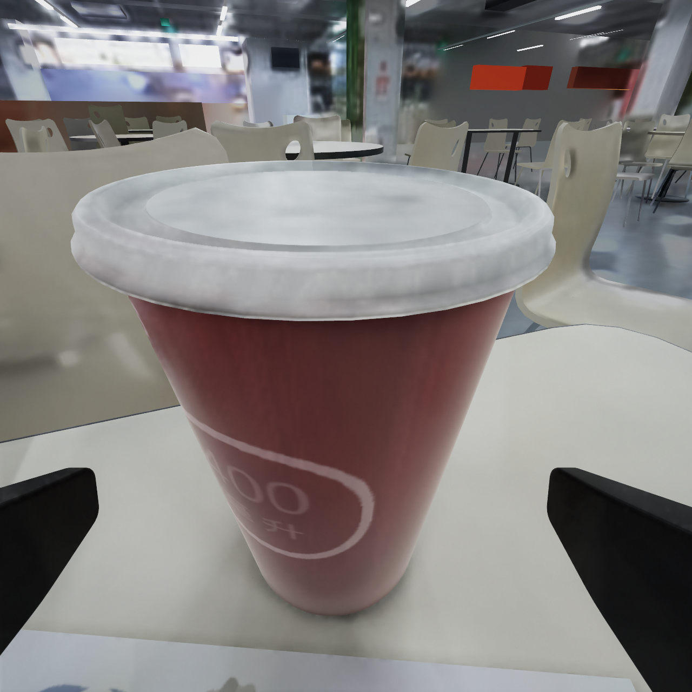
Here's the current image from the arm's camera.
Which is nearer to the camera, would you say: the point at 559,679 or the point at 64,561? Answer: The point at 64,561
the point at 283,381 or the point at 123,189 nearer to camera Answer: The point at 283,381
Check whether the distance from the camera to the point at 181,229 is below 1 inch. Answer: Nope
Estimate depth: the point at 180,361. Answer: Approximately 2.3 inches
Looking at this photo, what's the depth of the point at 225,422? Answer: Approximately 2.5 inches
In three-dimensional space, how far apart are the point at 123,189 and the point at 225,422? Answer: Approximately 2.0 inches
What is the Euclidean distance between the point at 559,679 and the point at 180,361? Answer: Approximately 5.2 inches
